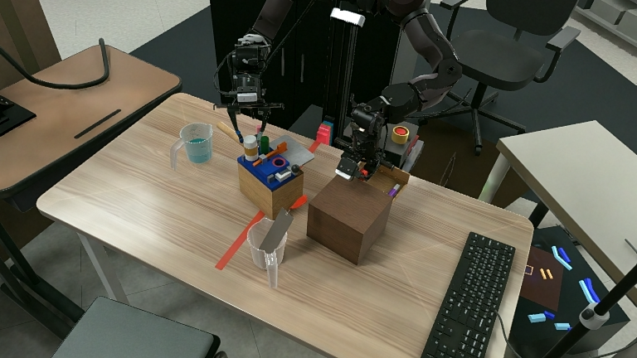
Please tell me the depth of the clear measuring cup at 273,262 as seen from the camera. approx. 1007mm
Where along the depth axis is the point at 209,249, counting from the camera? approx. 1109mm
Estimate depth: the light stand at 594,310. approx. 997mm
